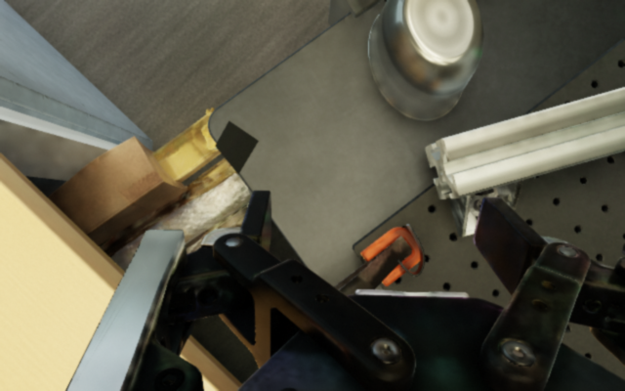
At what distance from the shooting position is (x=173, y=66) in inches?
40.79

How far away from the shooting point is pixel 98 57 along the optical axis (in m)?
1.034

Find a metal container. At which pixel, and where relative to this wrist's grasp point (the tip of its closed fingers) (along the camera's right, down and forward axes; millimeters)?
(448,33), offset (57, -101, 65)

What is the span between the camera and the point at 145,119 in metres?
1.031

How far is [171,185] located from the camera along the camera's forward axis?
2.137ft

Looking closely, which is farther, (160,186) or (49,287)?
(160,186)

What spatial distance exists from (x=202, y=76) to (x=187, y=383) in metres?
1.060

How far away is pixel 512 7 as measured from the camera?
302 mm

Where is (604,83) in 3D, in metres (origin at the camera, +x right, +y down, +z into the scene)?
(0.215, -0.082, 0.289)

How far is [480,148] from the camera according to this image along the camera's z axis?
247 millimetres

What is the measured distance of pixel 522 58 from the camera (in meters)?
0.301

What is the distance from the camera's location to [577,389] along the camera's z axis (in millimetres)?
77

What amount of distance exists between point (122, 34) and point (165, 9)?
132 mm

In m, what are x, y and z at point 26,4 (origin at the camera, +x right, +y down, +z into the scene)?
(-0.754, -0.504, 1.034)

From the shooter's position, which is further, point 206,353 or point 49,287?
point 206,353

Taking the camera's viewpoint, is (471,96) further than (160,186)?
No

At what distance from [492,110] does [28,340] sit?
389 mm

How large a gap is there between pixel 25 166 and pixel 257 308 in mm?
553
